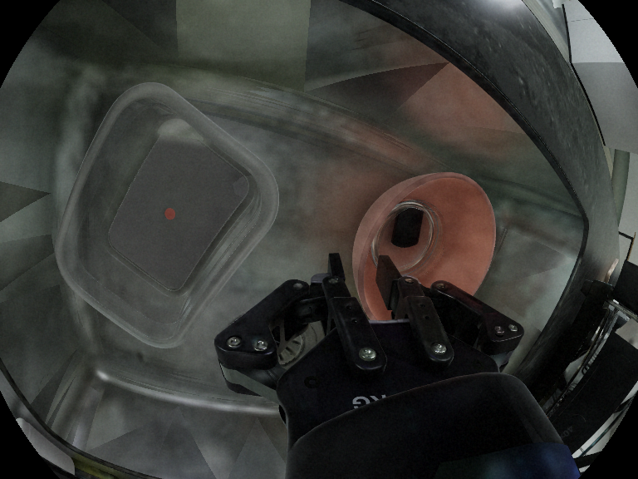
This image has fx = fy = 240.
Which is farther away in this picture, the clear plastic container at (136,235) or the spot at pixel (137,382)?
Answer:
The spot at pixel (137,382).
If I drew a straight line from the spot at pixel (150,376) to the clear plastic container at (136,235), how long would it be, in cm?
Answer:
Approximately 20.4 centimetres.
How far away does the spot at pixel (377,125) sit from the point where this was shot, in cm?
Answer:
Approximately 18.9 centimetres.
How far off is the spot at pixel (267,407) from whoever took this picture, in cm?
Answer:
Approximately 28.6 centimetres.
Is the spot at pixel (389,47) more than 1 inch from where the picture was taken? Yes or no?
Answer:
Yes.
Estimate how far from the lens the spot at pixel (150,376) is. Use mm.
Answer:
Approximately 238 millimetres.
